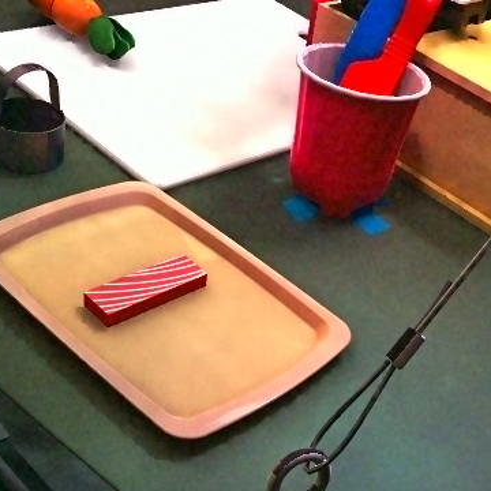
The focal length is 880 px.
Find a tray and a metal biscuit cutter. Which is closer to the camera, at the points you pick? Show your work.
Tray: pixel (201, 373), depth ≈ 50.9 cm
Metal biscuit cutter: pixel (40, 147), depth ≈ 63.0 cm
Comparison: 50.9 < 63.0
Closer to the camera: tray
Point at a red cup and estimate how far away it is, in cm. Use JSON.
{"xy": [336, 126], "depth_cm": 62.8}
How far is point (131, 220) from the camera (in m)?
0.615
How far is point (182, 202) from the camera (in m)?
0.652
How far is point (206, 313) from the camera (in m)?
0.553
